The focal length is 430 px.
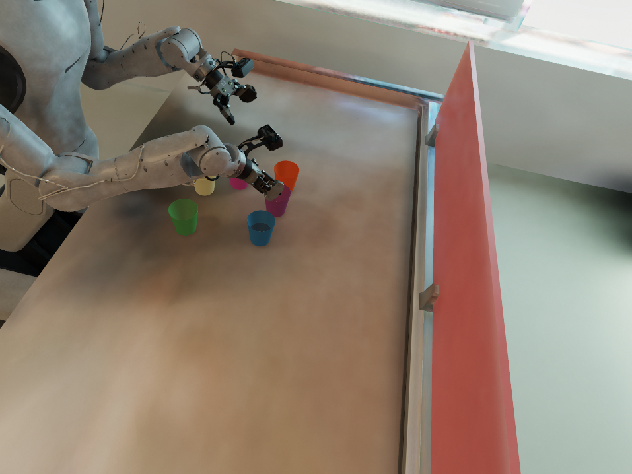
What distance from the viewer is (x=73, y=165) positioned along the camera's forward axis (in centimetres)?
93.6

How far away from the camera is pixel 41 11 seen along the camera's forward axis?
34.23 inches

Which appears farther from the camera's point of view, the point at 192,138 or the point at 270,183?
the point at 270,183

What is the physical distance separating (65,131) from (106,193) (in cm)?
30.1

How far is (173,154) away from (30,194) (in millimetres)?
597

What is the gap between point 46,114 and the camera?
3.373 feet

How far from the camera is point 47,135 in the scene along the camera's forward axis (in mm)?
1084

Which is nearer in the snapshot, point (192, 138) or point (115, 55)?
point (192, 138)

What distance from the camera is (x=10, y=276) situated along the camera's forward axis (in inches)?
59.29

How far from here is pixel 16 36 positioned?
839 millimetres

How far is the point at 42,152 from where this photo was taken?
89.6cm

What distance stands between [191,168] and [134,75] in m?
0.49

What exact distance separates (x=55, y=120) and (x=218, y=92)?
0.42 m

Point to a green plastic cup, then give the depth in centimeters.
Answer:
(187, 226), 119.2 centimeters

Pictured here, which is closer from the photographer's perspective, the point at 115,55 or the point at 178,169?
the point at 178,169

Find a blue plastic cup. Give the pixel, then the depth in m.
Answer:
[266,221], 1.246 m

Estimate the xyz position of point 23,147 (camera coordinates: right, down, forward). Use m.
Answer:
(-0.594, -0.180, 0.865)

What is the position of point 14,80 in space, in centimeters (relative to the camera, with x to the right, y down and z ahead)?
(-63.2, -32.6, 89.2)

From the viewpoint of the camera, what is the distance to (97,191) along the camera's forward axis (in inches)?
37.29
